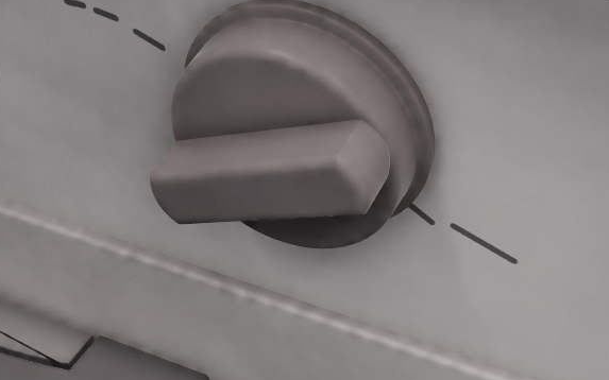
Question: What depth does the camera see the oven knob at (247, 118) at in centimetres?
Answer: 14.8 centimeters.

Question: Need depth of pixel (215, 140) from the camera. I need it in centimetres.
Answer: 15.3 centimeters.

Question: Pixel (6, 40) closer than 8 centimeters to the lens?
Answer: No.

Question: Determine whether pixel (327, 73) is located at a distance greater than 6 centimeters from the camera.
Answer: Yes.

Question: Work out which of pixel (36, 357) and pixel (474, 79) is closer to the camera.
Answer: Pixel (474, 79).

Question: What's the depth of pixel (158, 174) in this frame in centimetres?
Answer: 15.2 centimeters.

